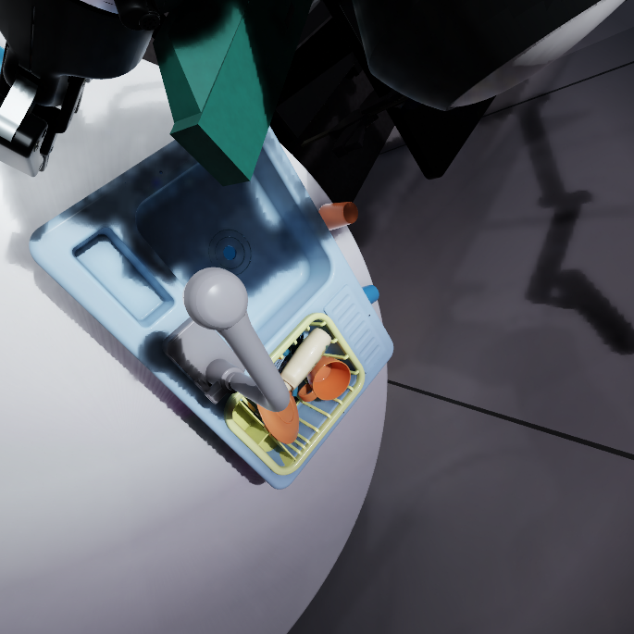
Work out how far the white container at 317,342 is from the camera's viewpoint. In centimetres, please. 45.2 cm
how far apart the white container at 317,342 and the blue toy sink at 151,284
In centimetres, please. 19.9 cm
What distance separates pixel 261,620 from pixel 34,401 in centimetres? 49.6 cm
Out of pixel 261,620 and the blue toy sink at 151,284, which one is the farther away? pixel 261,620
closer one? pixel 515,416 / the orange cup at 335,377 the orange cup at 335,377
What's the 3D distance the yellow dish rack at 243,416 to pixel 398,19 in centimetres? 42.3 cm
